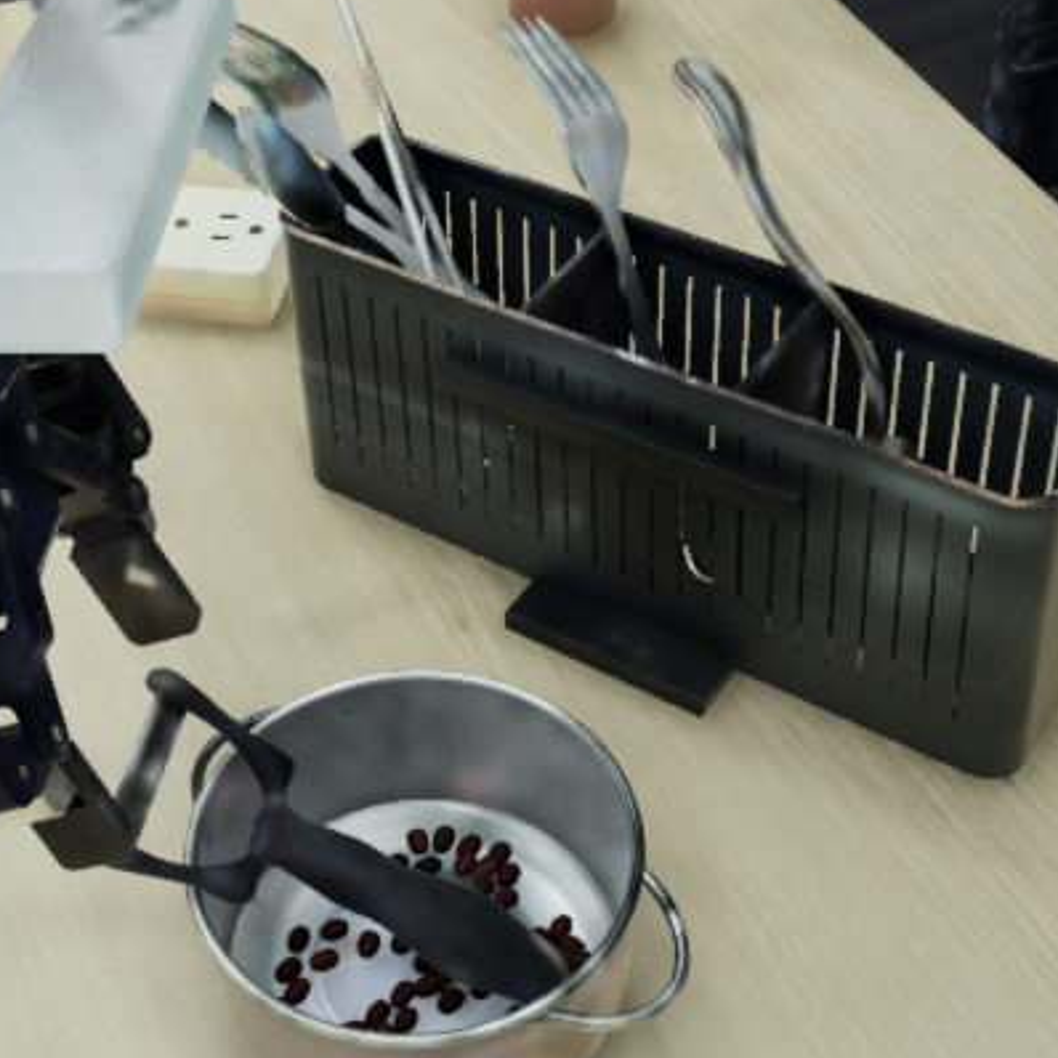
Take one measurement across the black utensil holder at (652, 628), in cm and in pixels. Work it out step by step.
True span: about 13.6 cm
Edge pixels: (598, 671), (741, 252)
Apparent span = sqrt((741 - 598)^2 + (671 - 252)^2) = 443 px
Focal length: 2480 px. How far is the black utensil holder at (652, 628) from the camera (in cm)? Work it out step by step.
Distance = focal length * true span / apparent span = 2480 * 13.6 / 443 = 76.1 cm
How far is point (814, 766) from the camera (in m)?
0.732
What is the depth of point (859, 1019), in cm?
66.5
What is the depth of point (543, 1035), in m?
0.625
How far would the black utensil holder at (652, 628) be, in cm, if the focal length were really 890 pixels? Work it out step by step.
Distance = focal length * true span / apparent span = 890 * 13.6 / 443 = 27.3 cm
